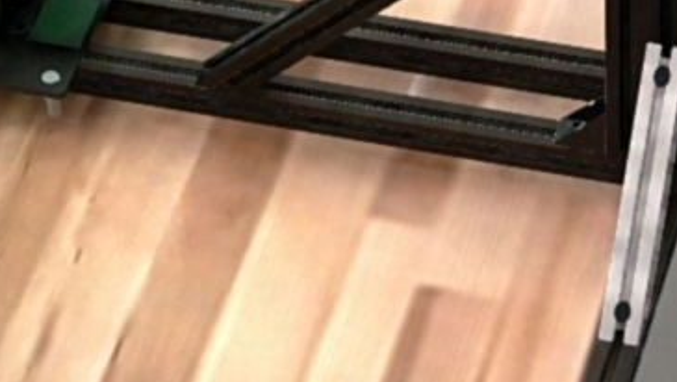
The spot at pixel (653, 117) is at a depth of two hundred three centimetres.
The spot at pixel (12, 297) is at a depth of two hundred seven centimetres.
The spot at pixel (292, 201) is at a depth of two hundred eleven centimetres.
The spot at pixel (653, 78) is at a depth of two hundred three centimetres.
The spot at pixel (21, 8) is at a depth of two hundred sixteen centimetres.
The spot at pixel (171, 256) is at a depth of two hundred eight centimetres.
The spot at pixel (171, 256) lies at a distance from the spot at pixel (210, 199) of about four centimetres.
From the viewpoint of this photo, the spot at pixel (210, 199) is two hundred eleven centimetres away.
